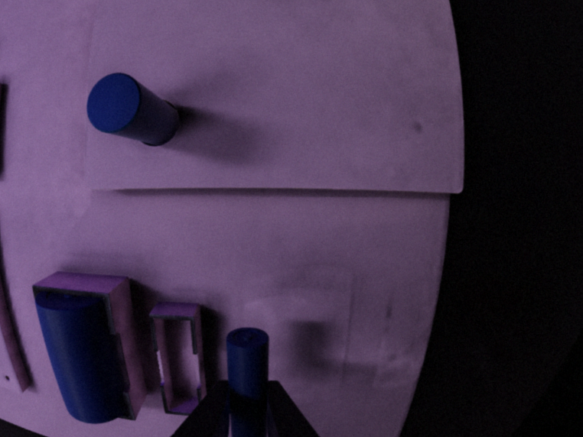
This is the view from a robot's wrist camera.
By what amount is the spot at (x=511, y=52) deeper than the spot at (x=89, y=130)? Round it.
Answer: 4 cm.
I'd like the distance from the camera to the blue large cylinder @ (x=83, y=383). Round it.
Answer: 9 cm.
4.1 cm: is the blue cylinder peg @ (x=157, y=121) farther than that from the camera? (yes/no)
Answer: Yes.
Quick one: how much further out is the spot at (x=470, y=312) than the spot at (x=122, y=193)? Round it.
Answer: 4 cm.
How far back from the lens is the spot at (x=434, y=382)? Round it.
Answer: 16 cm.
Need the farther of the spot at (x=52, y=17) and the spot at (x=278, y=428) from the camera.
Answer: The spot at (x=52, y=17).
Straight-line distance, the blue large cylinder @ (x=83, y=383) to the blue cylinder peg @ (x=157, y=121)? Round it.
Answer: 10 cm.
